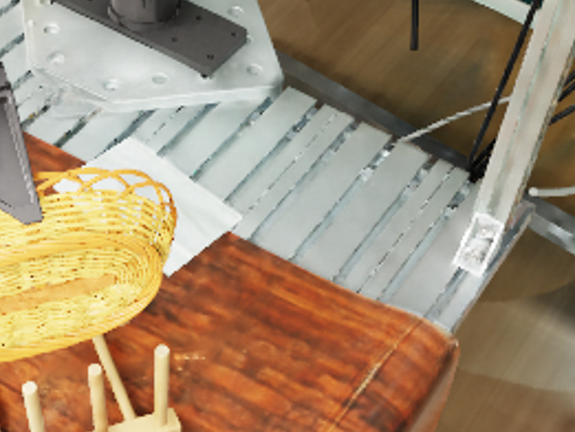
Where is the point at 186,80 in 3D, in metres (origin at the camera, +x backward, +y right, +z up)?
(-1.105, -0.094, 0.125)

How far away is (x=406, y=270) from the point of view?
1.014 meters

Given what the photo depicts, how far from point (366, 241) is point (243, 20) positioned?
276 mm

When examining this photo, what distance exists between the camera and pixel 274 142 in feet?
3.564

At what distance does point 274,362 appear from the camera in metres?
0.922

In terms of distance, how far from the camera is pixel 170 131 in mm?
1084

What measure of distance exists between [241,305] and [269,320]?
1.07 inches

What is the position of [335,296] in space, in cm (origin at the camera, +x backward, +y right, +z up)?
(-97.2, 3.9, -6.5)

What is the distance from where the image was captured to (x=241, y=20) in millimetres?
1171

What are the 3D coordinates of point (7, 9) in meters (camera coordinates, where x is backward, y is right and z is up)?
(-1.194, -0.280, 0.206)

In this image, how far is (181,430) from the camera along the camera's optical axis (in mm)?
873

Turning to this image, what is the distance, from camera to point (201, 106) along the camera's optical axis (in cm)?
110.9

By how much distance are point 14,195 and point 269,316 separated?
0.296 m

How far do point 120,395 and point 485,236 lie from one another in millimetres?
336

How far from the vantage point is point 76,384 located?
891 millimetres

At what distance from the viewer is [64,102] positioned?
3.599 feet

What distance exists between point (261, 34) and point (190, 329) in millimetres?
350
